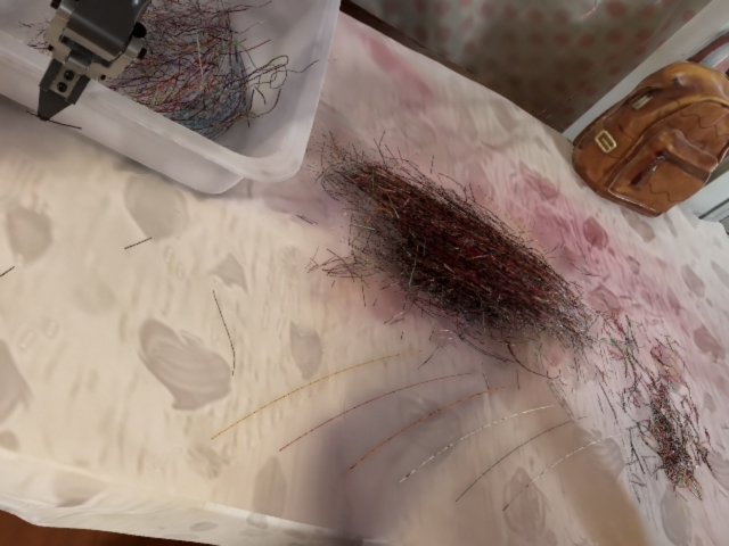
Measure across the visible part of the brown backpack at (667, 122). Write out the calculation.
Actual size ≈ 16.7 cm
Edges: (637, 85), (710, 173)
Size in pixels = √((710 − 637)² + (173 − 85)²) = 114 px
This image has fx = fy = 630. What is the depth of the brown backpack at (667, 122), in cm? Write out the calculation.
Distance from the camera = focal length × actual size ÷ size in pixels = 630 × 16.7 ÷ 114 = 92.3 cm
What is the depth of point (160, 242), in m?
0.479
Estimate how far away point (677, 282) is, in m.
0.931
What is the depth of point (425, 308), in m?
0.602
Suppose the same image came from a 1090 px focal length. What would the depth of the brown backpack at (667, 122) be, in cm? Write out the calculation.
Distance from the camera = focal length × actual size ÷ size in pixels = 1090 × 16.7 ÷ 114 = 159.7 cm
